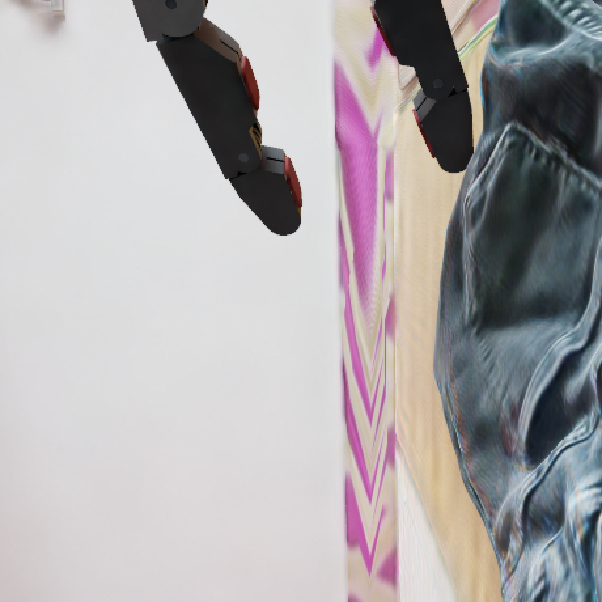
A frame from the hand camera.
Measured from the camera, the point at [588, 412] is 24.3 cm away.
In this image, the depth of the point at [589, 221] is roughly 26.3 cm.
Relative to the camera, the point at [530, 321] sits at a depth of 32.2 cm.
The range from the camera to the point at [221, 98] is 42.0 cm.
